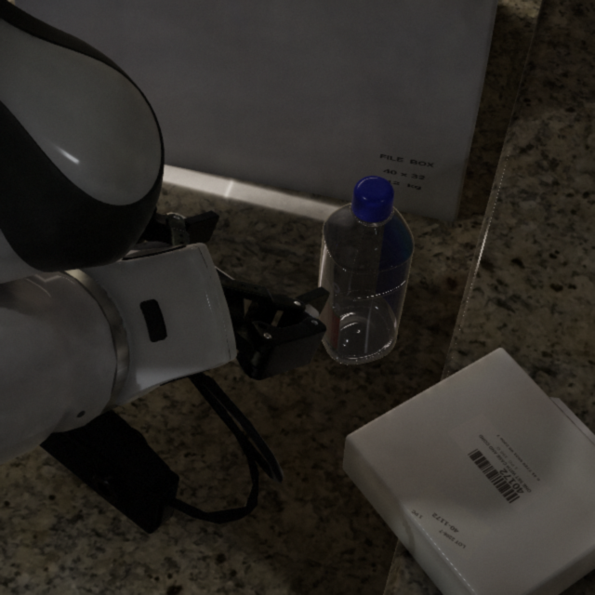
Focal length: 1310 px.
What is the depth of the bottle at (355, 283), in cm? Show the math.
Real size ≈ 6.9 cm
Opposite edges: (319, 281), (406, 288)
Apparent size = sqrt((406 - 319)^2 + (288 - 281)^2) = 87 px
Distance = focal length * real size / apparent size = 1310 * 6.9 / 87 = 103.9 cm
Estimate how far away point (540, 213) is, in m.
1.026
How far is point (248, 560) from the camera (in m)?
0.960
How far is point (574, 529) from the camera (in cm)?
80.9
